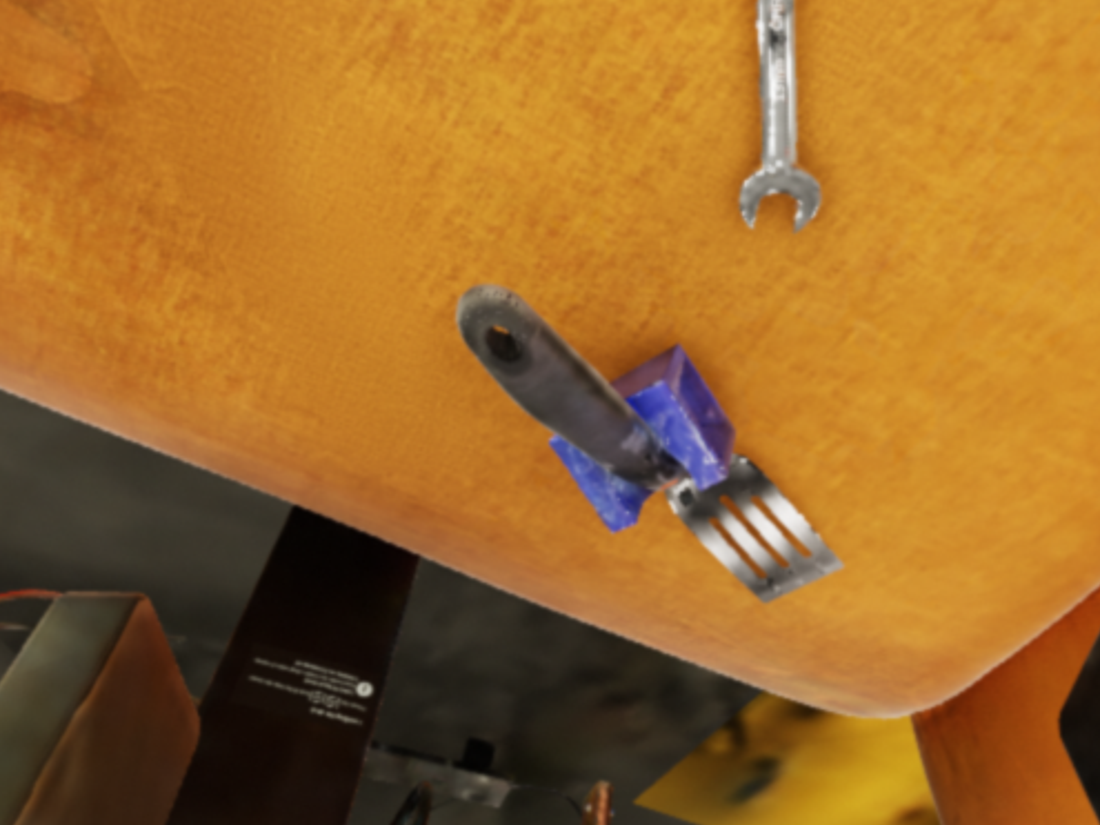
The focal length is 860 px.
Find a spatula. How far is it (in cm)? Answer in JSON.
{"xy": [605, 456], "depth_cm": 28.7}
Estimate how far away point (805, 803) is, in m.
1.347
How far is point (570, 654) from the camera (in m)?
1.156
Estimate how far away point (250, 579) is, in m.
1.092
